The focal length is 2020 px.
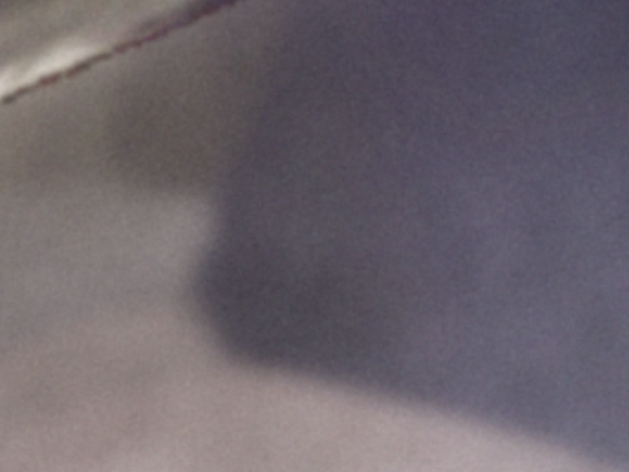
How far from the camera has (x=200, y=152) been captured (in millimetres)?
169

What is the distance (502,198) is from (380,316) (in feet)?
0.050

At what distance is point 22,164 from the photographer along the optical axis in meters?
0.163

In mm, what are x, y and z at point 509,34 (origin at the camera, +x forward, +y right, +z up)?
(176, 17, 17)

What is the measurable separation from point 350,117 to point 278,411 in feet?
0.094

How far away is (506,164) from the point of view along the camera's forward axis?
182 mm

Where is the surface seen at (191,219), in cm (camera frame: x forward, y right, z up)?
(17.1, -1.0, 0.1)

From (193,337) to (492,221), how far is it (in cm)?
2.9

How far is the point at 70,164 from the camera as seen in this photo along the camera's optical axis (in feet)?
0.540

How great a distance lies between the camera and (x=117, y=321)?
173mm

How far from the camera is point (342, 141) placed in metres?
0.174

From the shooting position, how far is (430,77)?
0.175 metres

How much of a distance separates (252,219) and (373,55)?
0.017 m

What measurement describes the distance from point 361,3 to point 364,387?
0.123 ft

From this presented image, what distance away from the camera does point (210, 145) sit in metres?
0.169

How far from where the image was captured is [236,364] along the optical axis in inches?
7.07

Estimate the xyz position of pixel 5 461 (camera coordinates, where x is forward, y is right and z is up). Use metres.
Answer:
(0.174, -0.027, -0.020)
